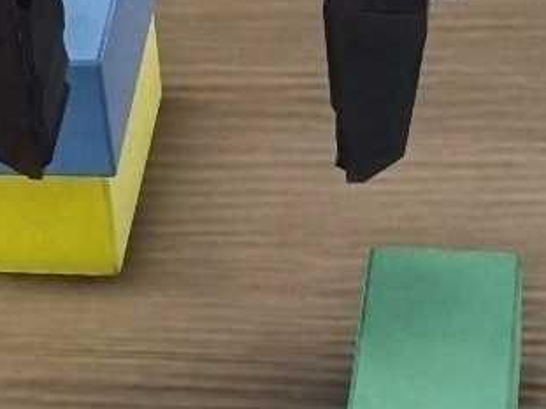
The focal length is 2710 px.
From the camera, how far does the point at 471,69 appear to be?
595 mm

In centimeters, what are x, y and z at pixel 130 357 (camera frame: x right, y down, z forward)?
(-2.8, 3.0, 53.2)

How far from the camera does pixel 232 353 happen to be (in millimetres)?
531

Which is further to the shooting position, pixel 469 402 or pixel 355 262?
pixel 355 262

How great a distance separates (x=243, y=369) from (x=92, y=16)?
7.5 centimetres

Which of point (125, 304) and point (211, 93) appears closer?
point (125, 304)

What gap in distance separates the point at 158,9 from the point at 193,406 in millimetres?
129

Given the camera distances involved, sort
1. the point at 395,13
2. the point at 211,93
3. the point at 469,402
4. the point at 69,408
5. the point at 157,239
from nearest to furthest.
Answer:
the point at 395,13, the point at 469,402, the point at 69,408, the point at 157,239, the point at 211,93

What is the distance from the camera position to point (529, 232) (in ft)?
1.81

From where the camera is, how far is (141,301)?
54.4 centimetres

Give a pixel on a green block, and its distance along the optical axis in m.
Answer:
(452, 385), 0.479 m

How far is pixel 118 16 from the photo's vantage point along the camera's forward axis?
527 mm

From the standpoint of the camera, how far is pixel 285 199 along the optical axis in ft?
1.86

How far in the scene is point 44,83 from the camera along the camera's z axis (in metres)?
0.46

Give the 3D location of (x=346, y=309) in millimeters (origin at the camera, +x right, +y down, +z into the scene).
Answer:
(15, 21, 539)

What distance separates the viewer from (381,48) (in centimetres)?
44.7

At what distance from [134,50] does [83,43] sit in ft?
0.10

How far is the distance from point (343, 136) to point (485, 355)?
53 millimetres
